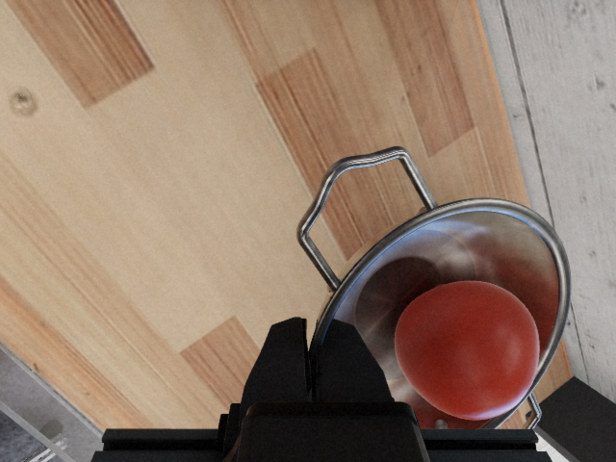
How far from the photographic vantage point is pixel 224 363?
0.744 feet

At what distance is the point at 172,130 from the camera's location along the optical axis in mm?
182

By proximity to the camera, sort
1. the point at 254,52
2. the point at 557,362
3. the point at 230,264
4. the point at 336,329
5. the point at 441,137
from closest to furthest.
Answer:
the point at 336,329
the point at 254,52
the point at 230,264
the point at 441,137
the point at 557,362

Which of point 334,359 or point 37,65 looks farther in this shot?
point 37,65

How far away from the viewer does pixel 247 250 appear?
0.694 feet

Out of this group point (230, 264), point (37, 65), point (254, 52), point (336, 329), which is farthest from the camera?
point (230, 264)

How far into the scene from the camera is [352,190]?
0.729 feet

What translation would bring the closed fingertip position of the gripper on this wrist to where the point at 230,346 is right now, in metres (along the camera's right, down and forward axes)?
(-0.039, 0.018, 0.078)

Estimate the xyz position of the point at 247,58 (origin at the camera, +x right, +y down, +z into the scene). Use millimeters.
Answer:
(-24, -68, 184)

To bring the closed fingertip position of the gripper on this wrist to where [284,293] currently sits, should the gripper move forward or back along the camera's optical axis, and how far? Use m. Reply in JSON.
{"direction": "forward", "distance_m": 0.080}

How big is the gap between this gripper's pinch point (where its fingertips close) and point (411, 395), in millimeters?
56

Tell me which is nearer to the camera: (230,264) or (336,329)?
(336,329)

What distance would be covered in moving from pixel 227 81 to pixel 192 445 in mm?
133

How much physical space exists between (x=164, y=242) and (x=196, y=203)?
0.070ft

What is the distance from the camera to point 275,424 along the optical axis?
7.1 cm

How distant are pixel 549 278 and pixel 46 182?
18.1 centimetres

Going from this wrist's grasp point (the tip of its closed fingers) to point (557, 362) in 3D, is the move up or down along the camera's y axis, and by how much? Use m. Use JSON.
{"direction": "down", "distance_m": 0.055}

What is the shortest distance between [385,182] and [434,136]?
0.033 meters

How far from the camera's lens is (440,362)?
0.141 m

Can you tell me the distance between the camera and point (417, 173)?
4.74 inches

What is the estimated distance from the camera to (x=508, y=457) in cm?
10.3

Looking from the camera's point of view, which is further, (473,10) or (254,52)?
(473,10)

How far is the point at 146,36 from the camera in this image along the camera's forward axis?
0.167 meters

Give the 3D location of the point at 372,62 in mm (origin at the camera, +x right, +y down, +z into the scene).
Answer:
(28, -74, 205)

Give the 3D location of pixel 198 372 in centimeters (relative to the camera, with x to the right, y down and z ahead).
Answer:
(-5.2, 6.8, 22.3)

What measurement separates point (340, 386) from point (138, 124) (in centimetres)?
12.4

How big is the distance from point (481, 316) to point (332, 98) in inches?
4.39
